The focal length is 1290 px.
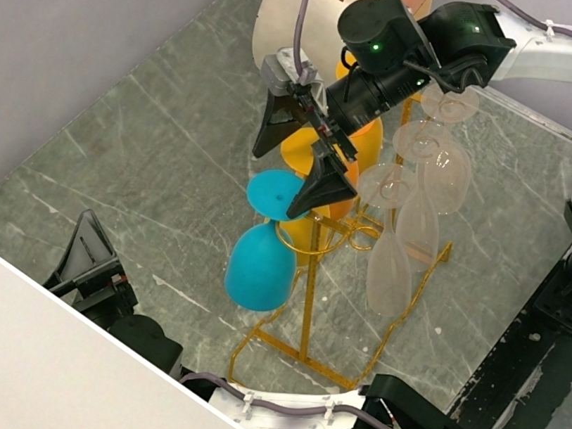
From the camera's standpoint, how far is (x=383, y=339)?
1.702 m

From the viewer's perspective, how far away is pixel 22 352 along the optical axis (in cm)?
75.3

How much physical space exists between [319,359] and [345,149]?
1.397 ft

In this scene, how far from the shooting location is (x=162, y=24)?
204.2cm

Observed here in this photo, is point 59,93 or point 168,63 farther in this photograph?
point 168,63

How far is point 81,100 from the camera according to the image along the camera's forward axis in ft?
6.410

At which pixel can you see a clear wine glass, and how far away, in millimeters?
[378, 193], 1451 millimeters

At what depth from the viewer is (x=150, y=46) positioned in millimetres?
2047

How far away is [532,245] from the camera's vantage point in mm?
1863

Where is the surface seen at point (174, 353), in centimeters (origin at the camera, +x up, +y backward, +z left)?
(-13.2, -122.3, 10.6)

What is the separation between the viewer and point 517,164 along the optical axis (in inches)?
77.10

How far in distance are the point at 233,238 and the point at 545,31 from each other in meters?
0.611

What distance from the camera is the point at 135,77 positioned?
6.579ft

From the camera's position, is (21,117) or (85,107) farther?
(85,107)

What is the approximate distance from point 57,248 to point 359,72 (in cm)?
61.5

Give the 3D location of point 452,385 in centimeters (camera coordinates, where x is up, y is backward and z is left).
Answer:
(-22.5, -170.5, -21.9)

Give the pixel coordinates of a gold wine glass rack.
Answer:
(295, 354)

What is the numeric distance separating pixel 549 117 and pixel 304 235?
27.17 inches

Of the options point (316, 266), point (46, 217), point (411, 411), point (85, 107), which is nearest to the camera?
point (411, 411)
